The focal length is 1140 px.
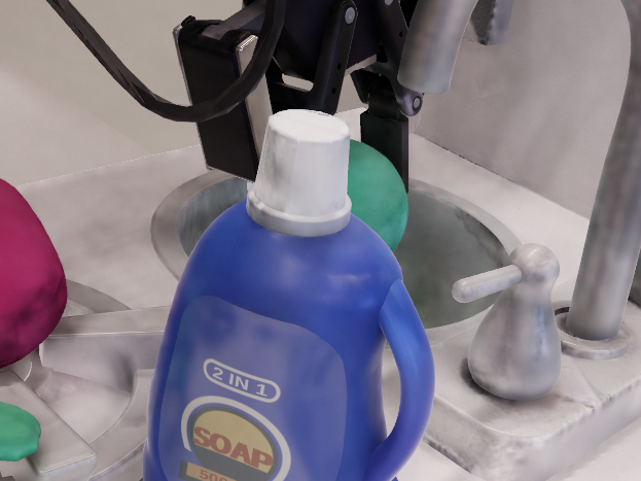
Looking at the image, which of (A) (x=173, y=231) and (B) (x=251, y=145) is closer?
(B) (x=251, y=145)

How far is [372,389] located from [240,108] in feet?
0.458

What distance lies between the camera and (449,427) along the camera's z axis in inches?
14.28

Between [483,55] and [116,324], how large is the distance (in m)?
0.277

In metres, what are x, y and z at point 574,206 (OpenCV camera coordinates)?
(0.124, -0.017, 0.549)

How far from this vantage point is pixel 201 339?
0.279 metres

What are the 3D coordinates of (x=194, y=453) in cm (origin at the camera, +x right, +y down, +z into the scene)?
(-3.2, 5.4, 29.2)

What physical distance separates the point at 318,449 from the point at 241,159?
155 millimetres

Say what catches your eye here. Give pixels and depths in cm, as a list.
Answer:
- tap spout (625,165): 37.3 cm
- blue bottle (308,461): 28.1 cm

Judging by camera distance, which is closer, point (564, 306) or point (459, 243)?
point (564, 306)

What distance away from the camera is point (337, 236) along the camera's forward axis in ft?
0.890

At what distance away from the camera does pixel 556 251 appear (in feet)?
1.667

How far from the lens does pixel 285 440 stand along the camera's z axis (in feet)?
0.915

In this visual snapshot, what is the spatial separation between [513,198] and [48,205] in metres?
0.220

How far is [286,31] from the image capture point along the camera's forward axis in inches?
15.94

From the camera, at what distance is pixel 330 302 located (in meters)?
0.264

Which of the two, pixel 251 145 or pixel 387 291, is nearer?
pixel 387 291

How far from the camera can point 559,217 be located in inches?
21.29
